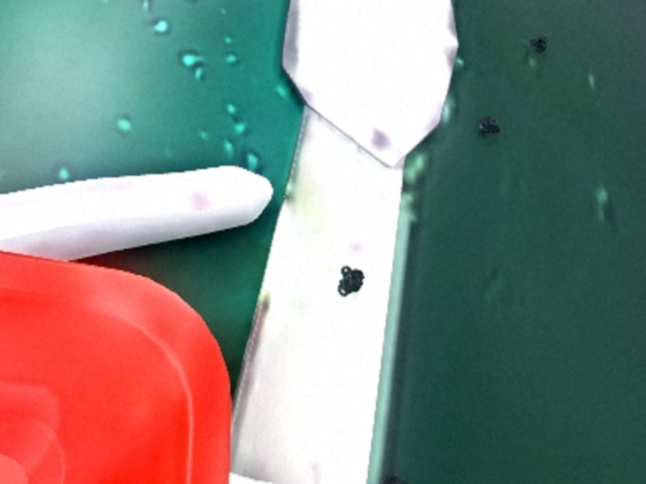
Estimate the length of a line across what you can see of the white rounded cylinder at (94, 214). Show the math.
Physical size ≈ 2.4 cm
Opposite edges: (89, 180), (101, 253)
Size in pixels = √((101 − 89)² + (253 − 180)²) = 74 px
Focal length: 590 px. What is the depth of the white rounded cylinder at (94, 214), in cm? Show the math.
Distance from the camera = focal length × physical size ÷ size in pixels = 590 × 2.4 ÷ 74 = 19.1 cm
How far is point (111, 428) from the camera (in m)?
0.11
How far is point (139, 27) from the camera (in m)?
0.26
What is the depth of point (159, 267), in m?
0.22
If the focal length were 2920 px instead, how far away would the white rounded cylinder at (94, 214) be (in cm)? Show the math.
Distance from the camera = focal length × physical size ÷ size in pixels = 2920 × 2.4 ÷ 74 = 94.7 cm
